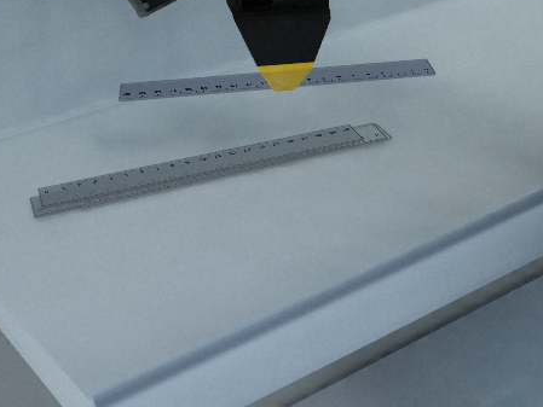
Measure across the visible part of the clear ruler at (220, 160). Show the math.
Physical span ≈ 20.9 cm
Edges: (40, 198), (356, 132)
Apparent span = √((356 - 40)² + (198 - 132)²) = 323 px
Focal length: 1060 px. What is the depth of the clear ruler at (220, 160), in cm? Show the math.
Distance = focal length × physical span / apparent span = 1060 × 20.9 / 323 = 68.6 cm
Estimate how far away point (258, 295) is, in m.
0.549
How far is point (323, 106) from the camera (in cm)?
78.3
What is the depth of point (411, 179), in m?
0.662
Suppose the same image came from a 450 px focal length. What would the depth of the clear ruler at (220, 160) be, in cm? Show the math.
Distance = focal length × physical span / apparent span = 450 × 20.9 / 323 = 29.1 cm
